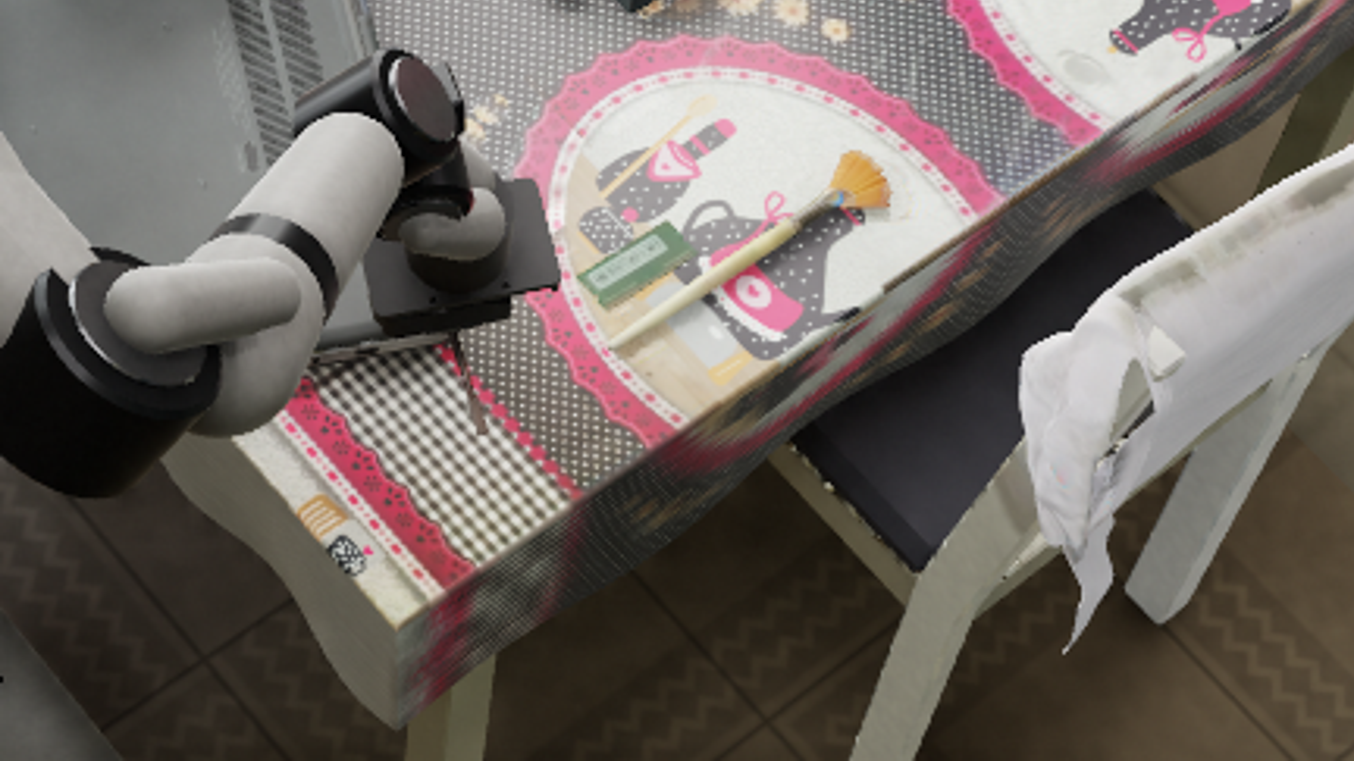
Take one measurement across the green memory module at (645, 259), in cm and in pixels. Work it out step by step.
Actual size ≈ 6.8 cm
Edge pixels: (591, 294), (683, 236)
Apparent size = sqrt((683 - 591)^2 + (294 - 236)^2) = 109 px
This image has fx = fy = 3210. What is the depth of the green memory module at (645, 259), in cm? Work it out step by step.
Distance = focal length * actual size / apparent size = 3210 * 6.8 / 109 = 200.3 cm
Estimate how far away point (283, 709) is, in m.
2.535
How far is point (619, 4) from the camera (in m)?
2.008
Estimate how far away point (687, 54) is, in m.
1.996
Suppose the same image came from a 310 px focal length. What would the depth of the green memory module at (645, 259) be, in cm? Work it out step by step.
Distance = focal length * actual size / apparent size = 310 * 6.8 / 109 = 19.3 cm
